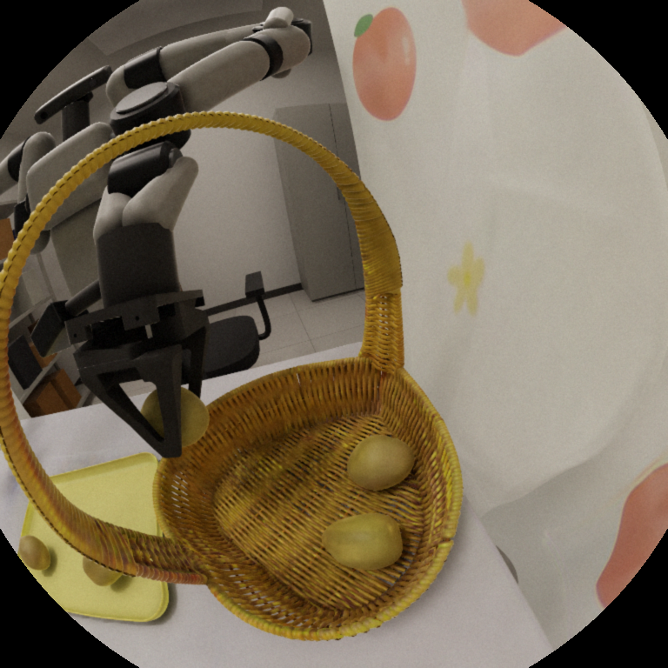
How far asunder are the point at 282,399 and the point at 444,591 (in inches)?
9.52

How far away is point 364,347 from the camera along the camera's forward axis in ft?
0.836

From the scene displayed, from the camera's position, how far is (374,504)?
20.3 cm

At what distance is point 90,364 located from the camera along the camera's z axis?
10.0 centimetres

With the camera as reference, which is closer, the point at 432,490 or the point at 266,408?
the point at 432,490

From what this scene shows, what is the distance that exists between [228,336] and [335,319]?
44.72 inches

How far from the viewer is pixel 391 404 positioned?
263 mm

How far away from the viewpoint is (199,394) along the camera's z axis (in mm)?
189

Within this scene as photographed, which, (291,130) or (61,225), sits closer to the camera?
(291,130)

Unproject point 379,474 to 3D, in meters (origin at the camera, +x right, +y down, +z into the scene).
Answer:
(0.037, 0.114, 0.194)

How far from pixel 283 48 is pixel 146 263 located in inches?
11.45

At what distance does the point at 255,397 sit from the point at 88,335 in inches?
7.25

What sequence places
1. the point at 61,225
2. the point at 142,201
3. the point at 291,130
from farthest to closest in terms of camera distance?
the point at 61,225, the point at 142,201, the point at 291,130

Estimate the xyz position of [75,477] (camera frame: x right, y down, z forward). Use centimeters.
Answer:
(-38.7, 21.5, 21.9)

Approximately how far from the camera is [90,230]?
28.4 cm

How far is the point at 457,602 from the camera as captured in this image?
0.112m

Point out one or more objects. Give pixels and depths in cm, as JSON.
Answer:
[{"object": "yellow wicker handbasket", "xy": [254, 418], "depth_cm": 27.1}]

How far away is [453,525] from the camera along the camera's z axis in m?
0.114
